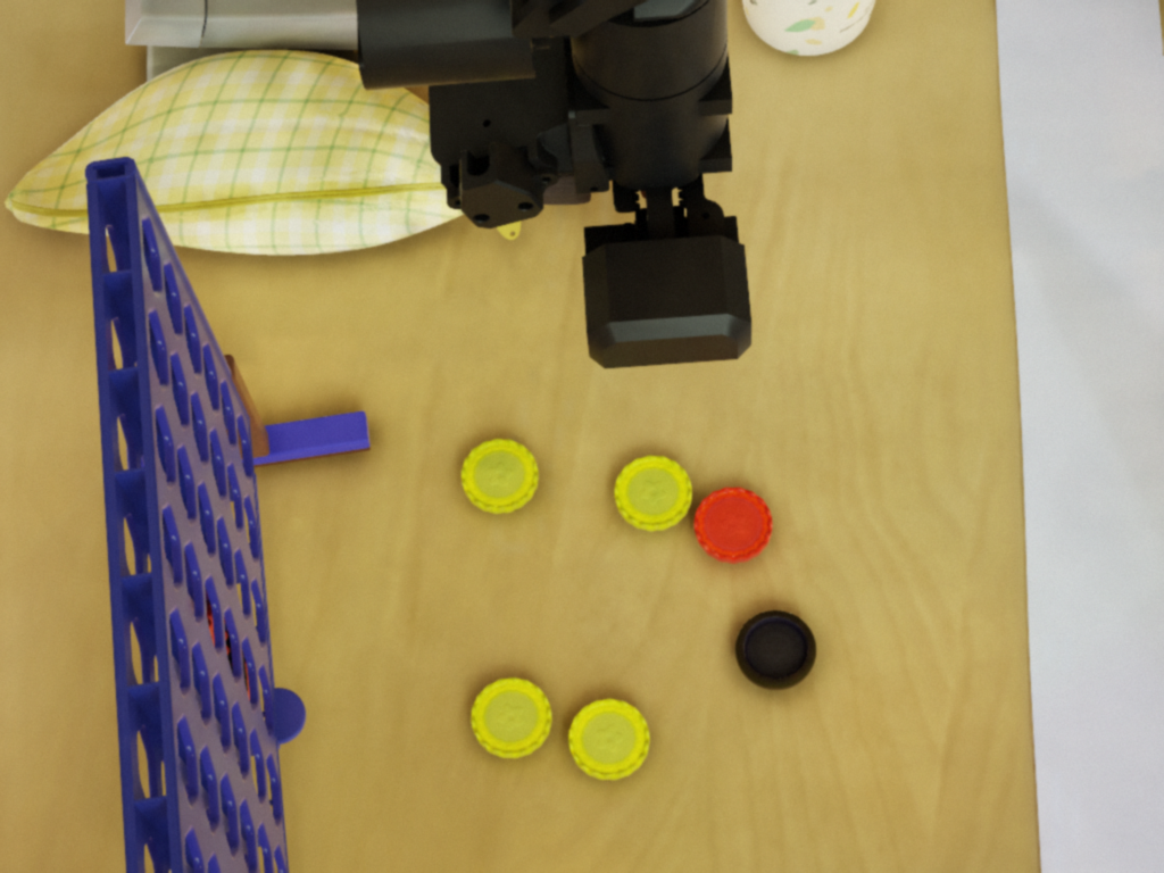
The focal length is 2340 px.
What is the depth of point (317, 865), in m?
0.914
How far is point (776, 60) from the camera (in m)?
1.052
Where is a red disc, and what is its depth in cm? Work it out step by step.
Location: (717, 523)
Edge pixels: (694, 525), (772, 525)
Size in pixels = 772 - 694 = 78 px
Real size ~ 3.2 cm
Depth = focal length * real size / size in pixels = 2340 * 3.2 / 78 = 96.0 cm
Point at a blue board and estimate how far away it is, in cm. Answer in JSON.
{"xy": [188, 543], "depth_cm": 76.3}
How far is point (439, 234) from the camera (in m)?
1.026
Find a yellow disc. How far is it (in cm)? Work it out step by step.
Location: (643, 506)
Edge pixels: (613, 493), (692, 493)
Size in pixels = 692 - 613 = 79 px
Real size ~ 3.2 cm
Depth = focal length * real size / size in pixels = 2340 * 3.2 / 79 = 94.8 cm
